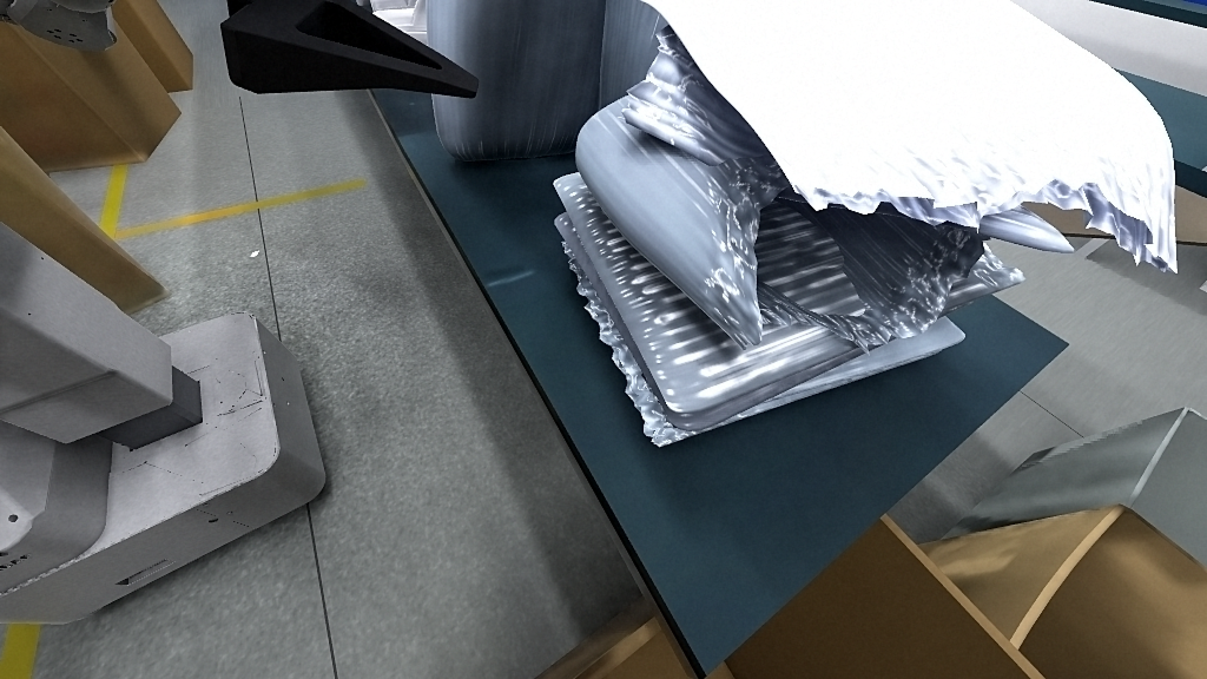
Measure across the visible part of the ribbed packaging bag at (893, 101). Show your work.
True size ≈ 20.6 cm
Edge pixels: (699, 67), (1172, 151)
Size in the image = √((1172 - 699)² + (151 - 67)²) = 480 px
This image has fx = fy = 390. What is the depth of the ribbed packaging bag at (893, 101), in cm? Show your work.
Distance = focal length · true size / size in the image = 390 · 20.6 / 480 = 16.7 cm
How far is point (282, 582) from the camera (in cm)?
86.0
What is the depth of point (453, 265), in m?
1.492
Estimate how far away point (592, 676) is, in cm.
24.2
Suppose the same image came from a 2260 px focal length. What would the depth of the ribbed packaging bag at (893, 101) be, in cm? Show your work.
Distance = focal length · true size / size in the image = 2260 · 20.6 / 480 = 97.0 cm
